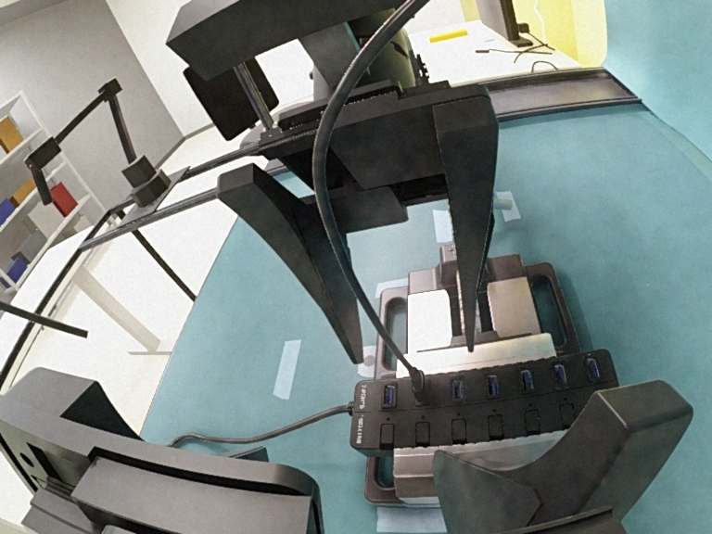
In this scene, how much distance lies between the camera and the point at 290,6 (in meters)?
0.092

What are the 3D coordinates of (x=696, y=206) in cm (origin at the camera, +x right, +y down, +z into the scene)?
(37.9, -6.8, 26.3)

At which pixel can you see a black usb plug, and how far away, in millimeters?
(417,382), 183 millimeters

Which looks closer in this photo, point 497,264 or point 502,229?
point 497,264

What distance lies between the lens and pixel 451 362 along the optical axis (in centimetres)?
21.0

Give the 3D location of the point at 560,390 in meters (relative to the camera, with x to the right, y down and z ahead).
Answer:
(0.116, 0.070, 0.170)

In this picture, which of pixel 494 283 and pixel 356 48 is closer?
pixel 356 48

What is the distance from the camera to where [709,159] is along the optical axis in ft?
0.955

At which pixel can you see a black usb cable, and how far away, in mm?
[346,85], 78 mm

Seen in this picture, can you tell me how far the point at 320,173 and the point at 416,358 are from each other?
0.157 metres

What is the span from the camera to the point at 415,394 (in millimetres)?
186

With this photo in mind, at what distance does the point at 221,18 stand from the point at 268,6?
1.6 centimetres

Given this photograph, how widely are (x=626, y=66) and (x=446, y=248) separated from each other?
22.20 inches

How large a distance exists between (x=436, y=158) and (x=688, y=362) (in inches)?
10.04

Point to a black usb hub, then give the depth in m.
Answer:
[464,413], 0.184 m

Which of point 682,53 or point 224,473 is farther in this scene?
point 682,53

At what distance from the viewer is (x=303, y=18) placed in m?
0.097

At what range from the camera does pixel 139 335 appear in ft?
4.718

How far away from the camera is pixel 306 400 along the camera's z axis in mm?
290

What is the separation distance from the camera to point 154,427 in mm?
318
